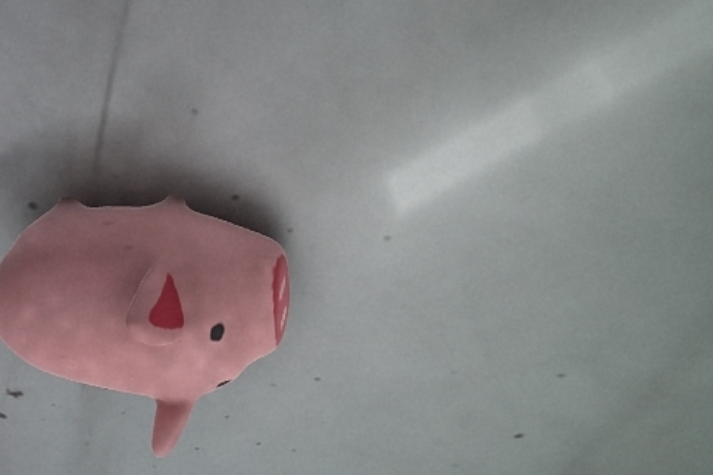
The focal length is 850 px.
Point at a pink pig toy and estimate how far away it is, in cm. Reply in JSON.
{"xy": [143, 288], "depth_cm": 11.7}
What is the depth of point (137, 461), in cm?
18.6
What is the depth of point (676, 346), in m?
0.133
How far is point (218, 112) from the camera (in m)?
0.126
